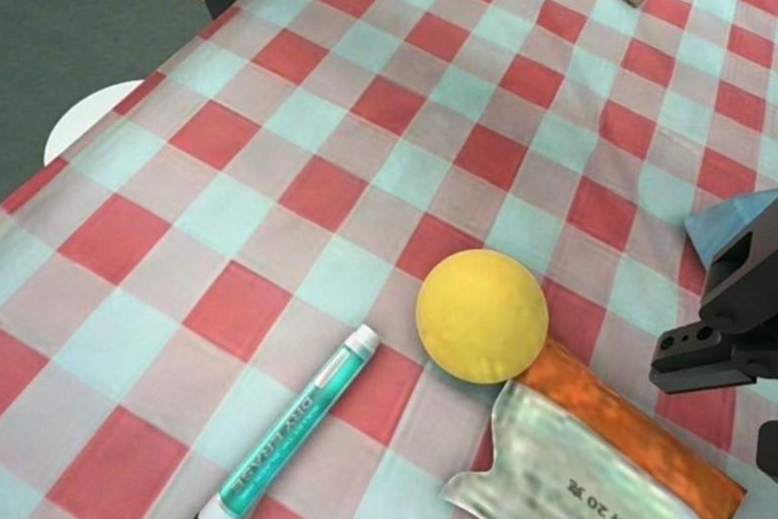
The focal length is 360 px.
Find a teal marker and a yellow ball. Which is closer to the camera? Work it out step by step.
Teal marker: pixel (338, 379), depth ≈ 17.1 cm
Yellow ball: pixel (478, 297), depth ≈ 14.9 cm
Comparison: 14.9 < 17.1
Closer: yellow ball
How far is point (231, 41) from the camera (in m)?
0.262
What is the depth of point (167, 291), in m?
0.191
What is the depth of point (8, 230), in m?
0.194
